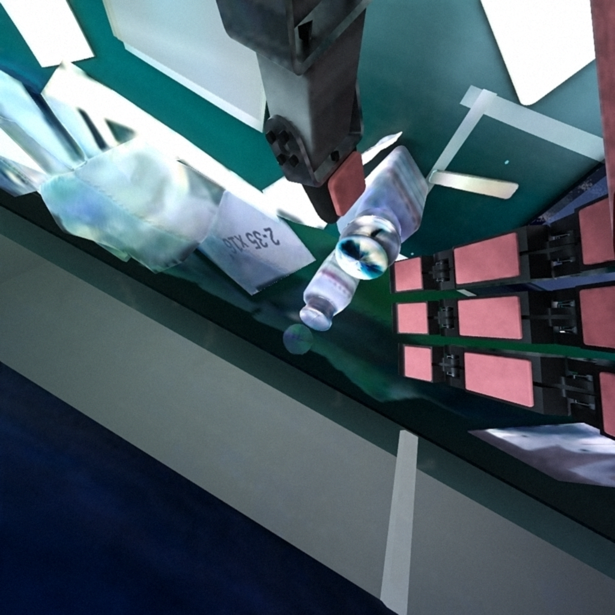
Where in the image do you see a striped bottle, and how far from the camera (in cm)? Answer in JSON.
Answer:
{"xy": [376, 236], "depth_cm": 12.4}

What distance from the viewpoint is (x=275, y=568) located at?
0.318 m

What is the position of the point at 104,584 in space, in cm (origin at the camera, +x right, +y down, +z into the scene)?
(-15.9, 21.7, 15.3)

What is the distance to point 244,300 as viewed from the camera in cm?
50.8

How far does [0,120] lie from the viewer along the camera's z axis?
30.3cm

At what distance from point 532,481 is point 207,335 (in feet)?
3.755

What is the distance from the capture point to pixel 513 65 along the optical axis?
125 mm

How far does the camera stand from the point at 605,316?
76 mm

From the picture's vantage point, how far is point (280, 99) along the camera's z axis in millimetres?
65

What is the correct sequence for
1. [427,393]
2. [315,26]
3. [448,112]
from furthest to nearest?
[427,393]
[448,112]
[315,26]

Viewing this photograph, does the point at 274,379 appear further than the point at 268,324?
Yes

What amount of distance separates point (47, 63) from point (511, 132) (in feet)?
1.785

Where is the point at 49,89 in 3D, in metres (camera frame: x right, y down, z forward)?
(-0.373, -0.315, 0.283)

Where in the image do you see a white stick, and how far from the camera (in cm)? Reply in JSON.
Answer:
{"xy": [508, 191], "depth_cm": 16.4}

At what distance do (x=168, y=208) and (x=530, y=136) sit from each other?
1.352 feet

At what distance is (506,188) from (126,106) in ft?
1.462

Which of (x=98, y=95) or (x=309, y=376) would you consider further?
(x=309, y=376)

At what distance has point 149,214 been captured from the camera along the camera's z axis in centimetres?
31.2

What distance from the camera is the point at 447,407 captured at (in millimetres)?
462
